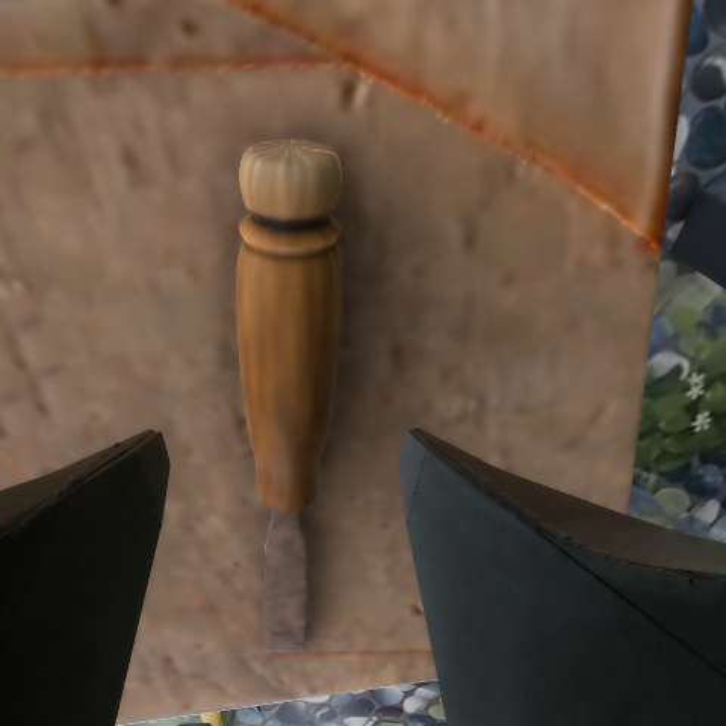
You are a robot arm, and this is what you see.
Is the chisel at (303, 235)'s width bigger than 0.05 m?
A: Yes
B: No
B

